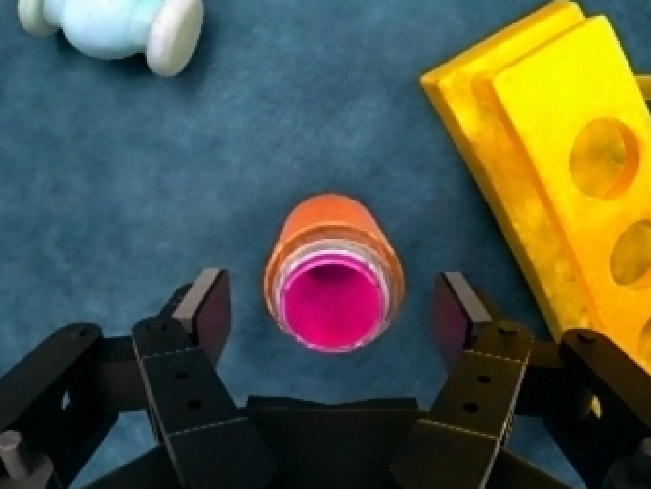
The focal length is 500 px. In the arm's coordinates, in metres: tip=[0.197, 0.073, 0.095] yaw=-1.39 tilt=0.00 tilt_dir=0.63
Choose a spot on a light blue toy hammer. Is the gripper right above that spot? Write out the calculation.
Light blue toy hammer: pixel (92, 16)
Where the gripper would land: (332, 249)
Gap right in the picture ≈ -0.088 m
Gap up in the picture ≈ 0.093 m
Picture right, in the arm's axes = (cos(yaw), sin(yaw)) = (cos(-1.39), sin(-1.39)) = (0.180, -0.984)
Picture up, in the arm's axes = (-sin(yaw), cos(yaw)) = (0.984, 0.180)
Move = gap right × picture right + gap up × picture up = -0.088 × (0.180, -0.984) + 0.093 × (0.984, 0.180) = (0.076, 0.103) m
Goal = tip + move = (0.197, 0.073) + (0.076, 0.103) = (0.273, 0.176) m
Length of the move = √(0.076² + 0.103²) = 0.128 m
Lined up (within 0.02 m)? 0.128 ≥ 0.02, so no
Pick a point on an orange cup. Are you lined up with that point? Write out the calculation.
Orange cup: pixel (333, 208)
Where the gripper would land: (332, 249)
Gap right in the picture ≈ 0.000 m
Gap up in the picture ≈ 0.022 m
Picture right, in the arm's axes = (cos(yaw), sin(yaw)) = (cos(-1.39), sin(-1.39)) = (0.180, -0.984)
Picture up, in the arm's axes = (-sin(yaw), cos(yaw)) = (0.984, 0.180)
Move = gap right × picture right + gap up × picture up = 0.000 × (0.180, -0.984) + 0.022 × (0.984, 0.180) = (0.022, 0.004) m
Goal = tip + move = (0.197, 0.073) + (0.022, 0.004) = (0.219, 0.077) m
Length of the move = √(0.022² + 0.004²) = 0.022 m
Lined up (within 0.02 m)? 0.022 ≥ 0.02, so no
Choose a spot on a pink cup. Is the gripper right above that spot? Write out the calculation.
Pink cup: pixel (323, 292)
Where the gripper would land: (332, 249)
Gap right in the picture ≈ -0.004 m
Gap up in the picture ≈ -0.015 m
Picture right, in the arm's axes = (cos(yaw), sin(yaw)) = (cos(-1.39), sin(-1.39)) = (0.180, -0.984)
Picture up, in the arm's axes = (-sin(yaw), cos(yaw)) = (0.984, 0.180)
Move = gap right × picture right + gap up × picture up = -0.004 × (0.180, -0.984) + (-0.015) × (0.984, 0.180) = (-0.015, 0.001) m
Goal = tip + move = (0.197, 0.073) + (-0.015, 0.001) = (0.182, 0.074) m
Length of the move = √((-0.015)² + 0.001²) = 0.015 m
Lined up (within 0.02 m)? 0.015 < 0.02, so yes
